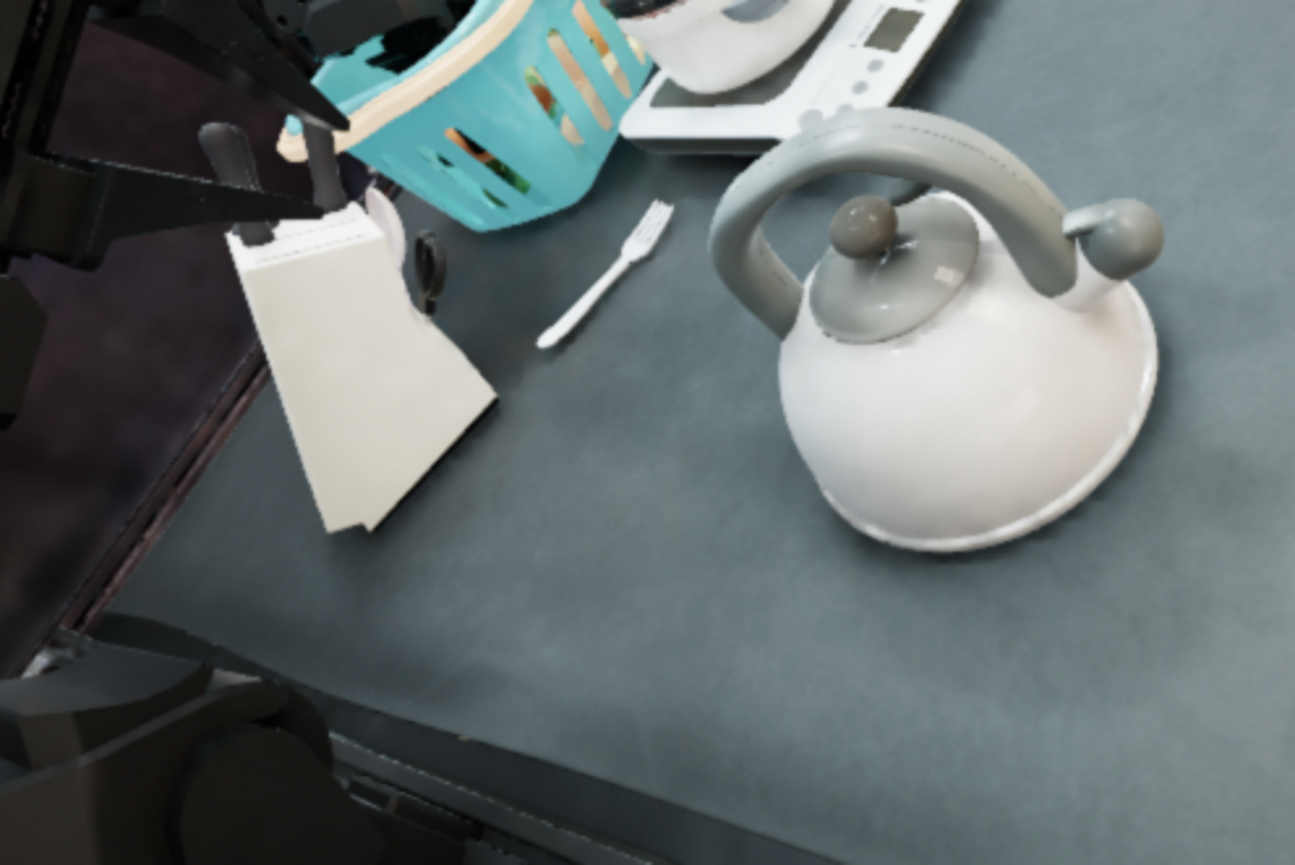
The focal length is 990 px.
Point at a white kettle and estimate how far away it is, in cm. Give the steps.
Location: (941, 427)
Edges: (872, 107), (1062, 512)
Span in the image = √((1062 - 872)² + (512 - 107)²) = 447 px
Physical span ≈ 13.2 cm
Depth = focal length × physical span / span in the image = 990 × 13.2 / 447 = 29.2 cm
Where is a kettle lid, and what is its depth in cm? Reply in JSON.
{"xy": [899, 270], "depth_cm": 28.6}
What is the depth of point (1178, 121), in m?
0.375
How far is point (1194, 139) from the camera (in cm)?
36.4
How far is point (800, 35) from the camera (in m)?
0.490
